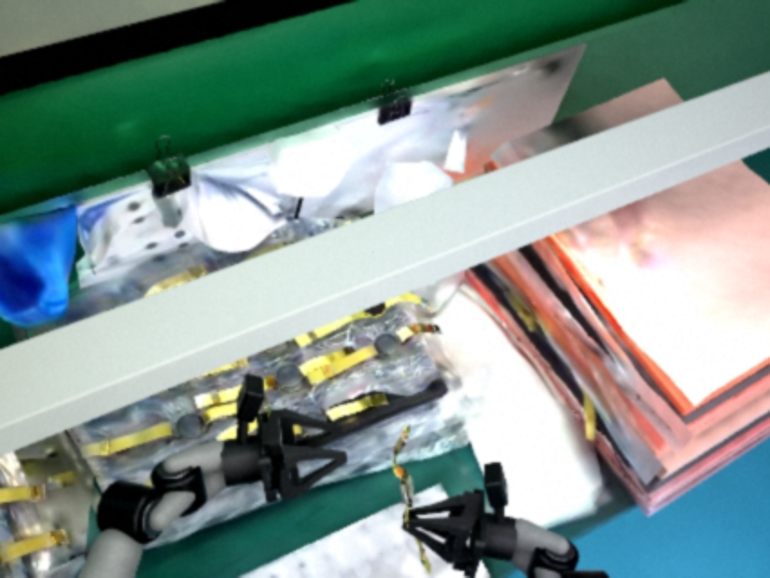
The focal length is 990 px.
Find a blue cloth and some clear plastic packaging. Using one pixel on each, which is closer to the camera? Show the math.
Blue cloth: pixel (35, 280), depth ≈ 129.8 cm
Clear plastic packaging: pixel (423, 360), depth ≈ 150.9 cm
Compare the depths: 129.8 < 150.9
Answer: blue cloth
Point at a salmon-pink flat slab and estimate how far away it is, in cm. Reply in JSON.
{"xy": [702, 445], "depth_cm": 145.1}
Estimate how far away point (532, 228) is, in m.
0.846
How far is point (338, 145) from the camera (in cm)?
147.7
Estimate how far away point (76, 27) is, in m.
1.227
